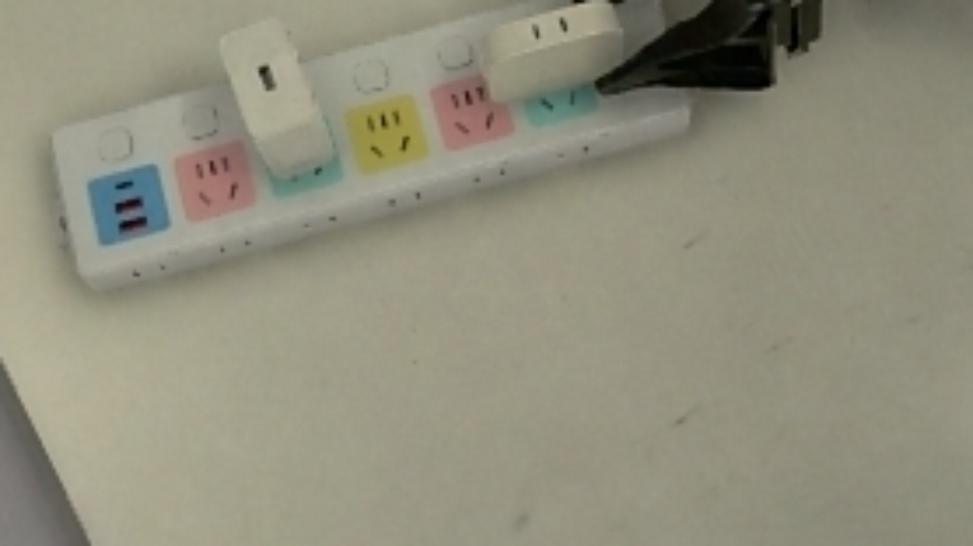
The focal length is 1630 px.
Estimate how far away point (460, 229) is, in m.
0.795
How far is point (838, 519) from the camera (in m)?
0.752
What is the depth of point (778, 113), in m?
0.811
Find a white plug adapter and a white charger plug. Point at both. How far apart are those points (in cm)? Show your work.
White plug adapter: pixel (589, 40), depth ≈ 73.4 cm
White charger plug: pixel (274, 57), depth ≈ 72.9 cm
Offset across the image ≈ 14.1 cm
Depth offset = 73.4 − 72.9 = 0.5 cm
Straight-line distance = √(offset across the image² + depth offset²) = √(14.1² + 0.5²) = 14.1 cm
